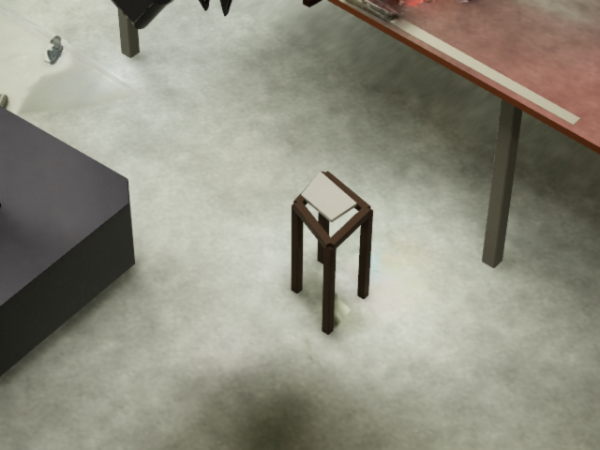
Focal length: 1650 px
The z-distance from the camera to the spot at 125,420 is 380 centimetres.
The z-distance from the camera to the spot at 57,368 is 391 centimetres.
The spot at 415,62 lies at roughly 474 centimetres from the camera.
The estimated depth of the spot at 490,56 from the camera is 363 centimetres.
The distance of the spot at 490,56 from the spot at 125,420 is about 117 centimetres.
